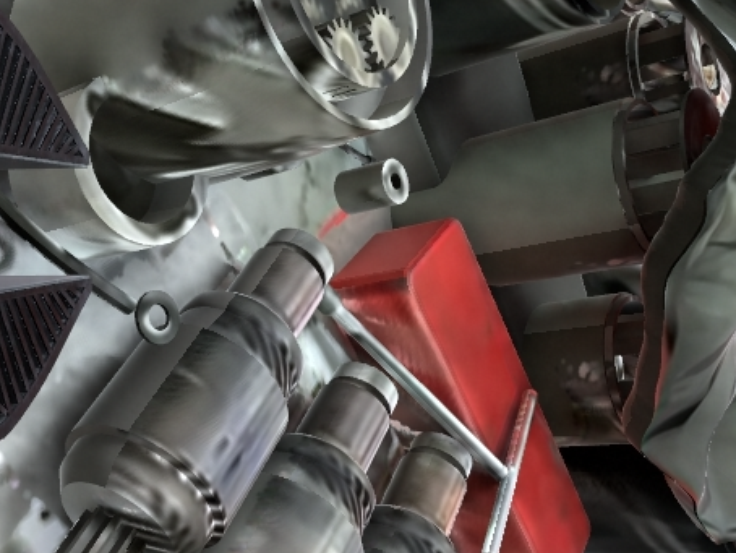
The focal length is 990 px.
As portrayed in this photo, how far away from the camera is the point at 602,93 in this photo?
53.3 cm

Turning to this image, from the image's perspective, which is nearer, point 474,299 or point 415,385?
point 415,385

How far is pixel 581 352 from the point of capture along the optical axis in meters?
0.48

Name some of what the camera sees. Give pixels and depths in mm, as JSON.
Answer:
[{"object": "starter armature", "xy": [172, 440], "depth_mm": 290}]

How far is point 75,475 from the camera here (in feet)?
0.95

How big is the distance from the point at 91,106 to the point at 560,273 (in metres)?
0.27

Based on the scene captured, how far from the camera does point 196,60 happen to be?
0.813 ft

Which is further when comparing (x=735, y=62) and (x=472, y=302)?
(x=472, y=302)

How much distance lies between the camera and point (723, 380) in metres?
0.43

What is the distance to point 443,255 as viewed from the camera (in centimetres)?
43.9

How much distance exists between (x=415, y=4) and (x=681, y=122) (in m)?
0.17

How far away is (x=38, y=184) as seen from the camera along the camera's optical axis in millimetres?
264

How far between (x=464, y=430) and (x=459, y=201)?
0.353ft

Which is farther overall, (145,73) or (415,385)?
(415,385)

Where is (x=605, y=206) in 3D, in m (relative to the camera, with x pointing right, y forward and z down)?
(0.102, 0.426, -0.030)

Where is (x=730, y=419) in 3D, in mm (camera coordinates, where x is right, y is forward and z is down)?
(170, 471, 67)

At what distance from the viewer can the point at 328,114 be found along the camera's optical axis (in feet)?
0.83

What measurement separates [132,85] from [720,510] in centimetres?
33.5
